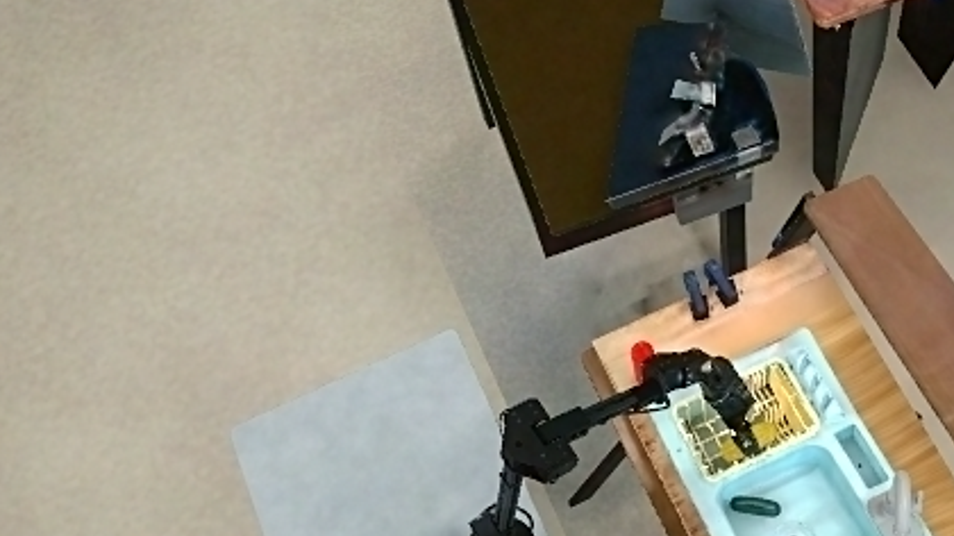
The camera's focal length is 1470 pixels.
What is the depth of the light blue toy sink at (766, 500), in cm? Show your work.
Physical span ~ 26.7 cm
Opposite edges: (707, 531), (876, 445)
Span in the image = sqrt((876 - 707)**2 + (531 - 445)**2) = 190 px
Distance from the camera = focal length * physical span / span in the image = 1470 * 26.7 / 190 = 206.6 cm
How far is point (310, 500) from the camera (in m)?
2.191
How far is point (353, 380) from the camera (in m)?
2.284
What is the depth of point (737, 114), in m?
2.513
